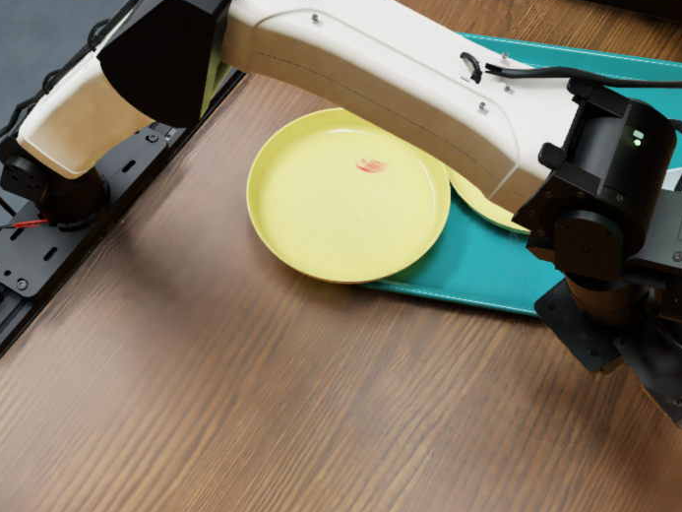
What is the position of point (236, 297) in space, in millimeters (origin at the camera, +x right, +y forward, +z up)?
(-94, 819, -38)

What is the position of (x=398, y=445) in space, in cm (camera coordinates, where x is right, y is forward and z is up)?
(4.8, 74.2, -15.8)

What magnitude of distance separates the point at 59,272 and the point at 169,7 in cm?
43.1

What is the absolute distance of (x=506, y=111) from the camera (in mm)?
446

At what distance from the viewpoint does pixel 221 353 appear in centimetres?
79.3

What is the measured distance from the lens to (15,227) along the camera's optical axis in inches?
32.69

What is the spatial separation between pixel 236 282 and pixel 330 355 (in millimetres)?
114

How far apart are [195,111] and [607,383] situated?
43.9cm

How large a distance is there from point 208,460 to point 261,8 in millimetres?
429

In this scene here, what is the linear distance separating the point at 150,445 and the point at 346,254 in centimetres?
23.6

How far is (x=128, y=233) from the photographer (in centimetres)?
85.9

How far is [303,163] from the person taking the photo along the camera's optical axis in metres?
0.85

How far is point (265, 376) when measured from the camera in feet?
2.56

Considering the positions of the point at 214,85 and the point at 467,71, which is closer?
the point at 467,71

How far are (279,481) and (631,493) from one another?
0.943 ft

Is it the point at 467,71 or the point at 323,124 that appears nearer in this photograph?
the point at 467,71

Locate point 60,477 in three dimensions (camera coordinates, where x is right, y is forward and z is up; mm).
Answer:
(-233, 750, -184)

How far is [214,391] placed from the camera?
0.78 meters

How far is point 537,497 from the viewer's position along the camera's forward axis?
28.04 inches

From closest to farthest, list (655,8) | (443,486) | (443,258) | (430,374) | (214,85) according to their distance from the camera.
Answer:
(214,85) < (443,486) < (430,374) < (443,258) < (655,8)

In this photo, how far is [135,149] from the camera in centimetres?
86.5

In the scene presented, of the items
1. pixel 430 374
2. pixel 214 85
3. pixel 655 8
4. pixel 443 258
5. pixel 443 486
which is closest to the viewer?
pixel 214 85

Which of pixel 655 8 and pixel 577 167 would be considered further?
pixel 655 8
